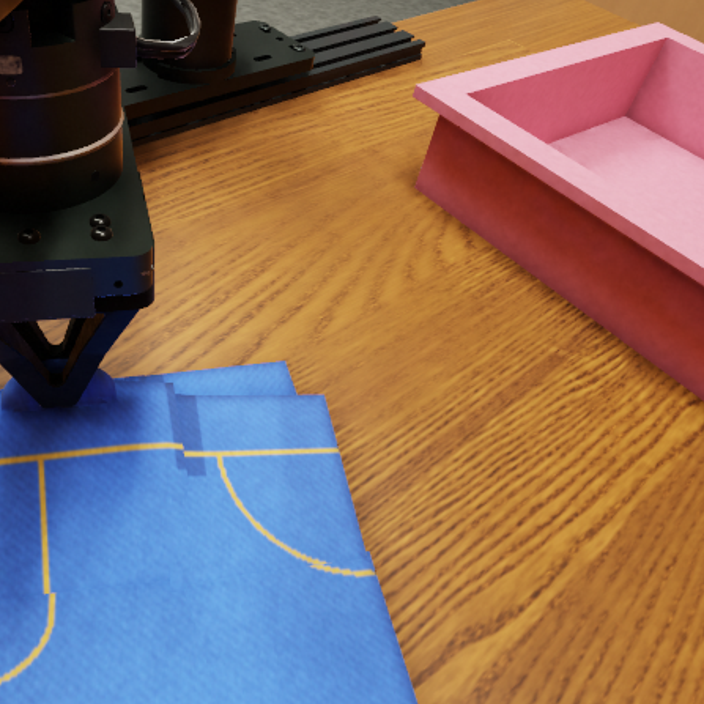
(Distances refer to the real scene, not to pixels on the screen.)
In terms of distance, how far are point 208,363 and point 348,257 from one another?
0.13m

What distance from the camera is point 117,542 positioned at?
0.26 meters

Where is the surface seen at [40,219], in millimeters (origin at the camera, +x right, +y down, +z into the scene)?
(-86, -37, 189)

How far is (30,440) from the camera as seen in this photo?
0.873ft

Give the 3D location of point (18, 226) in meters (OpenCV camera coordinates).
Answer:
(-0.091, -0.034, 0.185)

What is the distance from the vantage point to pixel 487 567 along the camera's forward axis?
1.008ft

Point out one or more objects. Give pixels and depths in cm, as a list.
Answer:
- pink rectangular container [703,208]: 55.9 cm

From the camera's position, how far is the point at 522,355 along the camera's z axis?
0.41 m

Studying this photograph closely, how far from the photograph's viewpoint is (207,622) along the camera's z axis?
0.815ft

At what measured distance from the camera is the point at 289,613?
26.0cm

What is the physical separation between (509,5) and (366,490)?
0.67 m

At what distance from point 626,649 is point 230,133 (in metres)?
0.40

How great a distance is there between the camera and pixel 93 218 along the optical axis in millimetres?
190

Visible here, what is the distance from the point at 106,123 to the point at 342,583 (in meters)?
0.18

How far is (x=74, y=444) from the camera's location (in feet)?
0.89

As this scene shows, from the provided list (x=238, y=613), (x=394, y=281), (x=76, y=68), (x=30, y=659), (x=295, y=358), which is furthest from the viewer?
(x=394, y=281)

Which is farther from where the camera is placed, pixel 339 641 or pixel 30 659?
pixel 339 641

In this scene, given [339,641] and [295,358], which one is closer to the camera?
[339,641]
